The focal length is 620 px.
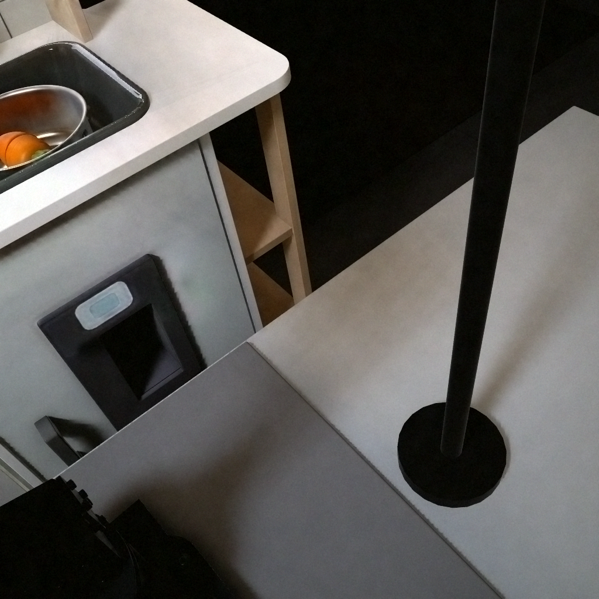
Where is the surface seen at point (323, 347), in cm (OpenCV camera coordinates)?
(1.9, 3.8, 48.3)

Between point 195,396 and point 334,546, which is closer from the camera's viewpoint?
point 334,546

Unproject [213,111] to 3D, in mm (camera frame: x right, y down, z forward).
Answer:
(-68, -150, 491)

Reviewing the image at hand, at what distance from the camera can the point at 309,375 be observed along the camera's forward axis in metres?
0.468

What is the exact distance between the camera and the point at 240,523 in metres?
0.397

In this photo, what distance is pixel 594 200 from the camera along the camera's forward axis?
548mm

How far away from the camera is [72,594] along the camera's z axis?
0.279 metres

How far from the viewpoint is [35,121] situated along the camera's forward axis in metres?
0.584

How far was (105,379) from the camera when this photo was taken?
0.583m

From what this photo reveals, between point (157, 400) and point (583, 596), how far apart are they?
1.439ft

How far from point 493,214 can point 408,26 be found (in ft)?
5.118

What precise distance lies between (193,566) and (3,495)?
321 millimetres

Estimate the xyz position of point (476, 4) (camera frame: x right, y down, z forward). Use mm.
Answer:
(473, -788, 1646)

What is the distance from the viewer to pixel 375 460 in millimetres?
419

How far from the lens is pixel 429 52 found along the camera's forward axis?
5.007ft

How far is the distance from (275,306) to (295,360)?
0.343 metres

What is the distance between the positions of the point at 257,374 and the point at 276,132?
236mm

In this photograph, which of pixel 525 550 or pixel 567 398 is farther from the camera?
pixel 567 398

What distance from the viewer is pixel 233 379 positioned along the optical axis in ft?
1.533

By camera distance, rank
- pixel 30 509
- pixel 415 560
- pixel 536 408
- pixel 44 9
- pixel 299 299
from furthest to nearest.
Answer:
pixel 299 299 → pixel 44 9 → pixel 536 408 → pixel 415 560 → pixel 30 509

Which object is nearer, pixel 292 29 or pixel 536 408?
pixel 536 408

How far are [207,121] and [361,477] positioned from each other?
29.4 cm

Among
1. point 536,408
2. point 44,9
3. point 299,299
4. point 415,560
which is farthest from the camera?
point 299,299
